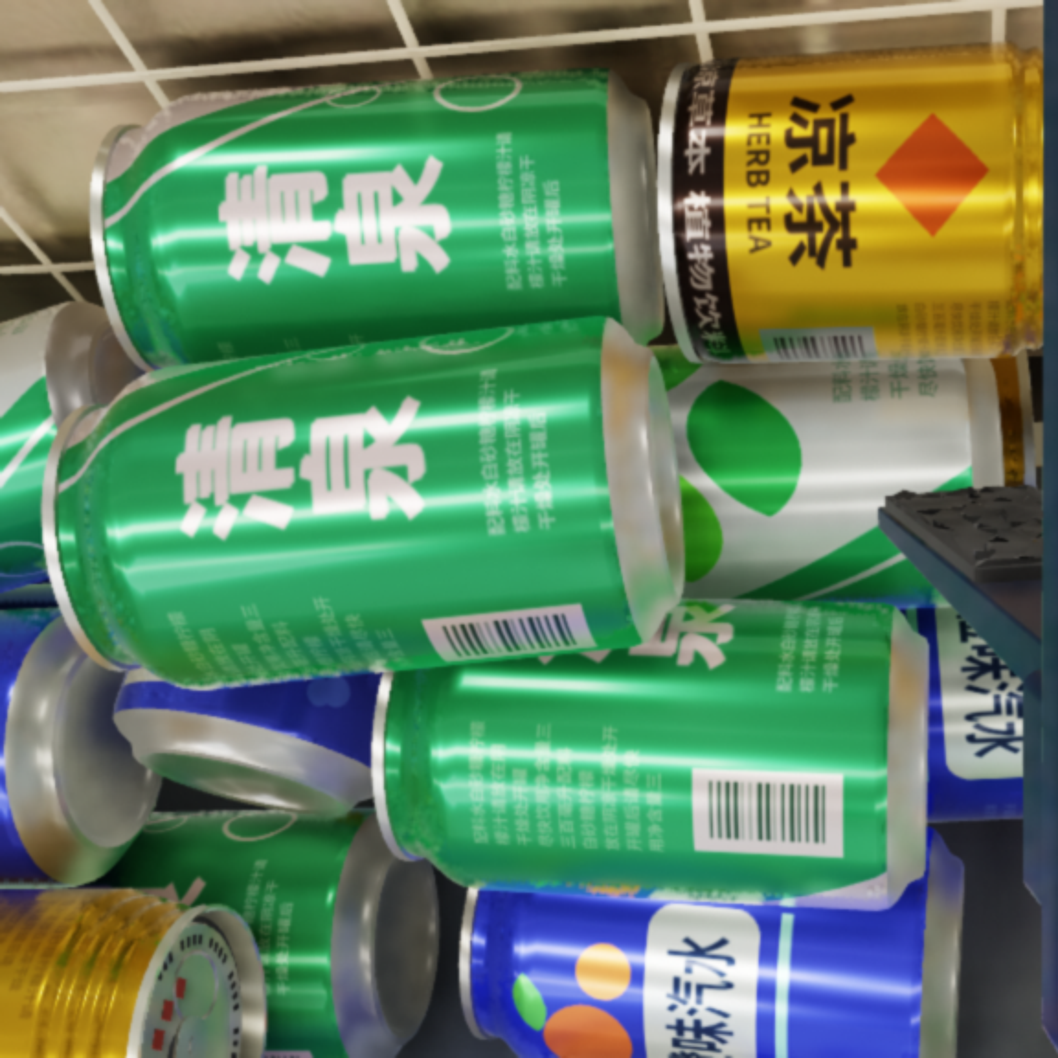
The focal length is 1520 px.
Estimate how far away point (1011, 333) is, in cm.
31.0
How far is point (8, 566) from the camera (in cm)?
38.0
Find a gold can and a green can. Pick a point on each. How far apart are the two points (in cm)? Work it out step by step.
Gold can: pixel (790, 263), depth ≈ 30.4 cm
Green can: pixel (746, 695), depth ≈ 30.5 cm
Difference across the image ≈ 8.7 cm
Depth difference = 30.5 - 30.4 = 0.1 cm
Straight-line distance = √(difference across the image² + depth difference²) = √(8.7² + 0.1²) = 8.7 cm
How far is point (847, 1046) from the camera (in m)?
0.336
